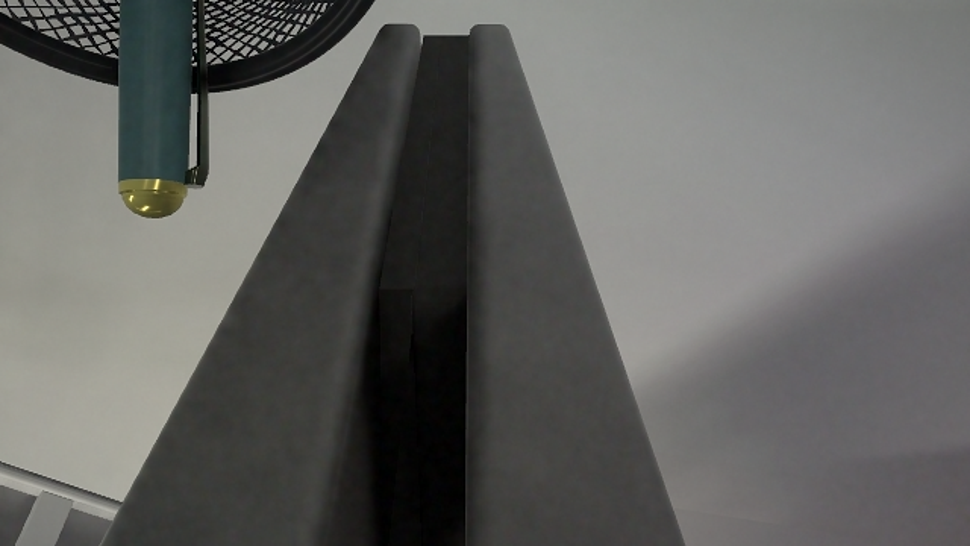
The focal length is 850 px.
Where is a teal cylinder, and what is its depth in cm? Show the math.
Pixel: (164, 169)
Edges: (118, 109), (208, 109)
Span in the image = 208 - 118 = 90 px
Physical span: about 1.4 cm
Depth = focal length * physical span / span in the image = 850 * 1.4 / 90 = 13.2 cm
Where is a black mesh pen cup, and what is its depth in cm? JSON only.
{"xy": [249, 70], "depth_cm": 14.9}
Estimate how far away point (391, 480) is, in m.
0.048
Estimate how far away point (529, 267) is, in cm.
4.6
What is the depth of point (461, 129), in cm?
6.6
